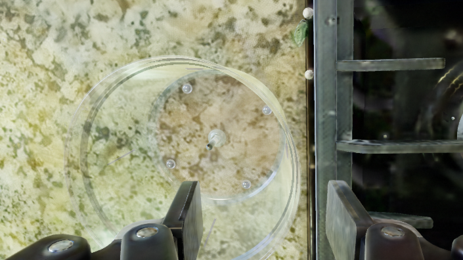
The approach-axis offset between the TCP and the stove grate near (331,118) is 13.1 centimetres.
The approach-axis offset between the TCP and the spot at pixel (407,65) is 11.5 centimetres.
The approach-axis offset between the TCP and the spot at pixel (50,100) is 18.1 centimetres.
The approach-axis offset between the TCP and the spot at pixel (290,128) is 15.8 centimetres.
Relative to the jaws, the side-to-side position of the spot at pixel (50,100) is 18.0 centimetres to the left.
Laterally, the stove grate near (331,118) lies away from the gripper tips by 5.4 centimetres to the right.
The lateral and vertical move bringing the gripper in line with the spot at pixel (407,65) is 10.0 centimetres to the right and 4.7 centimetres up.
